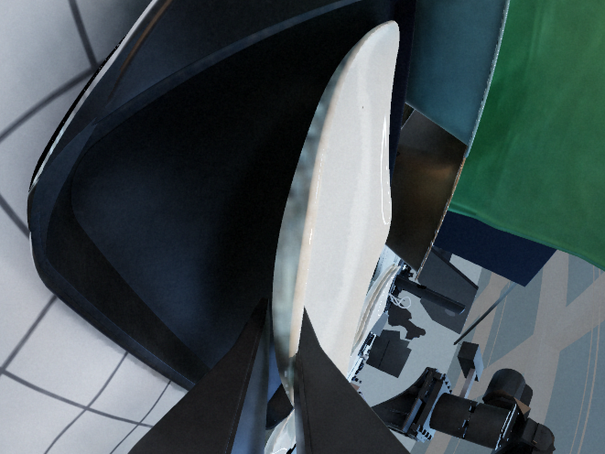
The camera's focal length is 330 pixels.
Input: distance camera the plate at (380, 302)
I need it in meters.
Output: 0.851 m
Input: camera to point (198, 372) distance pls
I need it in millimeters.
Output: 158 mm
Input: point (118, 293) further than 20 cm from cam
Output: No
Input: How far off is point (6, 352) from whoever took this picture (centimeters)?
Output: 6.5 cm
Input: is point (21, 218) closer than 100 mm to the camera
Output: Yes
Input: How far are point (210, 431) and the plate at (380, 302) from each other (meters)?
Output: 0.846 m
